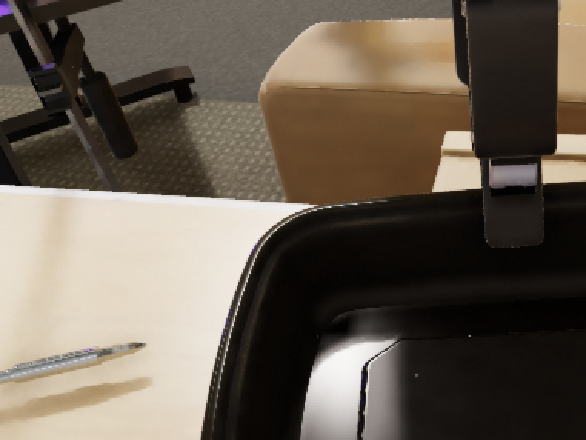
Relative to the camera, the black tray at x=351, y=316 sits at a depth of 33.8 centimetres.
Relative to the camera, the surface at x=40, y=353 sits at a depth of 41.4 centimetres.
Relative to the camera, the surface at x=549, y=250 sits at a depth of 31.7 centimetres.
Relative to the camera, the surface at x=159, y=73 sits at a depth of 192.8 centimetres.
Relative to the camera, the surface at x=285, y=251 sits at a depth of 32.2 centimetres.
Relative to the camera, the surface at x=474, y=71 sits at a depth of 23.3 centimetres.
